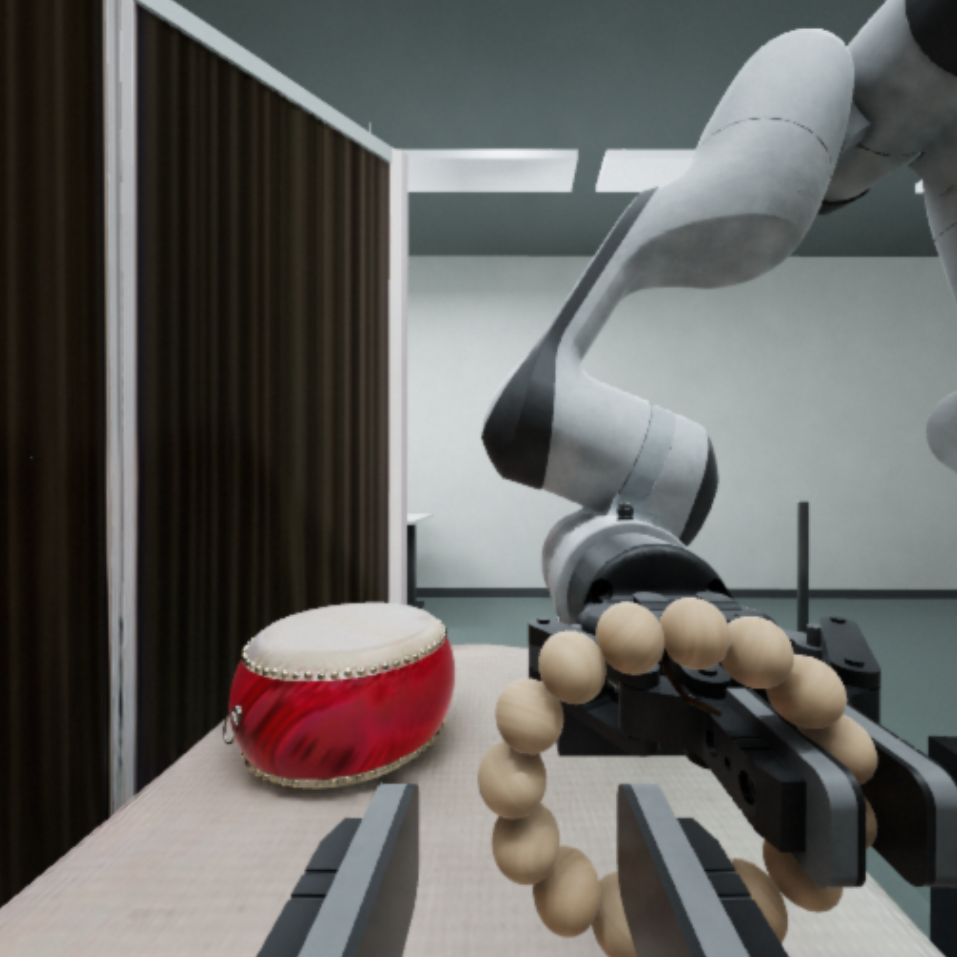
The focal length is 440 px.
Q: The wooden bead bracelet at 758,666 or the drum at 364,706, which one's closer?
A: The wooden bead bracelet is nearer the lens.
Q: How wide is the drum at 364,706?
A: My estimate is 8.5 in.
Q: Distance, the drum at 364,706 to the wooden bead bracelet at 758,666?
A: About 15.7 in.
